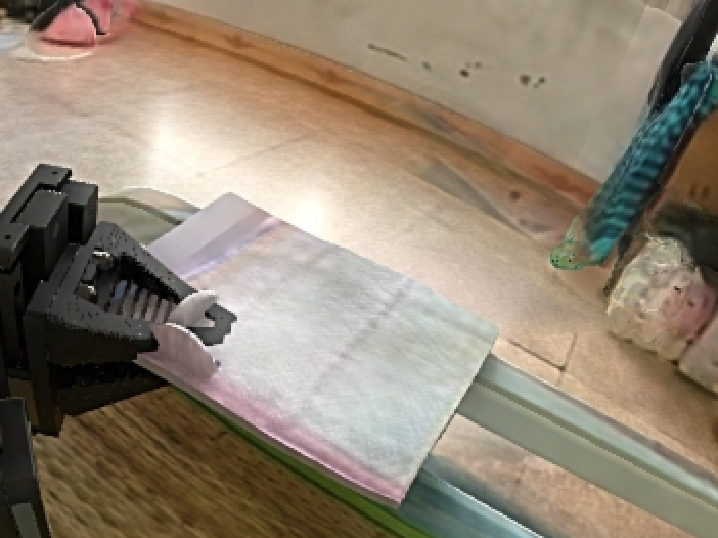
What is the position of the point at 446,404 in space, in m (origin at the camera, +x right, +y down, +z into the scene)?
(0.036, 0.055, 0.233)

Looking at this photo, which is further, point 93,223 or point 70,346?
point 93,223

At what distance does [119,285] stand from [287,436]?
3.93 inches

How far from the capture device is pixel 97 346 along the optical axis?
0.197 meters

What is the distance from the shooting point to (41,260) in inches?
7.60

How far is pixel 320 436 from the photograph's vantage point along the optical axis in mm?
201

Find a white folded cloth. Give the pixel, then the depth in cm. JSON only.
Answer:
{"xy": [305, 359], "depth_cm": 23.3}

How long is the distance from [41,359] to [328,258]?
148mm

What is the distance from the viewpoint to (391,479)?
19.7cm

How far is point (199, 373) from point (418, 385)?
0.290ft

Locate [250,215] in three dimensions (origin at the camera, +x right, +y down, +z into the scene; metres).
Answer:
(-0.057, -0.029, 0.309)

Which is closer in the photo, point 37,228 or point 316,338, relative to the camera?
point 37,228

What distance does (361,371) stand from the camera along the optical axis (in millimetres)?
235

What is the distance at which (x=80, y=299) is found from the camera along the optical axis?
7.78 inches

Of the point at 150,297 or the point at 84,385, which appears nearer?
the point at 84,385

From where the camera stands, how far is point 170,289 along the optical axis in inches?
9.20

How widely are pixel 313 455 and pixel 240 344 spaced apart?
57 millimetres

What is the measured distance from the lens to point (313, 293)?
0.269 metres
